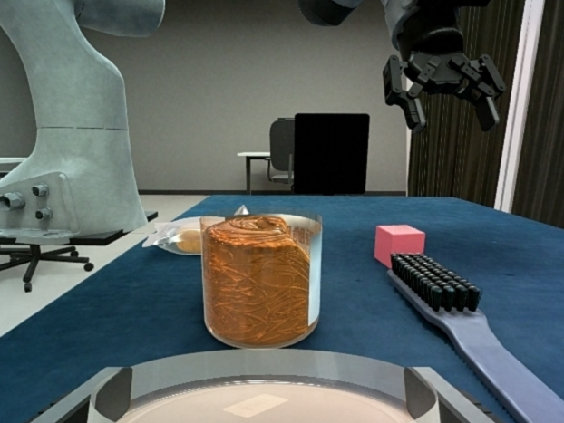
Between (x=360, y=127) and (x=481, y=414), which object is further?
(x=360, y=127)

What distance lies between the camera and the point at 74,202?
0.407m

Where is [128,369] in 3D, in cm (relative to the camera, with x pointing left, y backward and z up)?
(4.5, -9.4, -4.6)

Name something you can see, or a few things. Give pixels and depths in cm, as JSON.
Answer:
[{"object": "bagged food", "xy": [183, 235], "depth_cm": 36.0}, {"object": "clear snack tub", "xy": [253, 268], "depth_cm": 18.1}]

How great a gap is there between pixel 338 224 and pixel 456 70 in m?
0.258

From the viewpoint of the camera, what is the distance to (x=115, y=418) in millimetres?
87

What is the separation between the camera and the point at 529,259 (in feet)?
1.179

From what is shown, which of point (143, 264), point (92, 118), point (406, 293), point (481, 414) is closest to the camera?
point (481, 414)

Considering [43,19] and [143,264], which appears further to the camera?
[43,19]

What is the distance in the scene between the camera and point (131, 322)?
22.7 cm

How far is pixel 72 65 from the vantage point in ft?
1.292

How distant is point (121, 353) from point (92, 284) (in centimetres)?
12.1

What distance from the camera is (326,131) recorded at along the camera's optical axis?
1.723 metres

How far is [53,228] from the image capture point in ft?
1.376

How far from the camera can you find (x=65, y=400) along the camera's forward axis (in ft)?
0.244

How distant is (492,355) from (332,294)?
11.7cm

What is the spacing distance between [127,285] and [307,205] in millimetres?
445

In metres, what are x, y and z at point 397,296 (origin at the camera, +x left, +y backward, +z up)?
(-0.095, -0.268, -0.070)
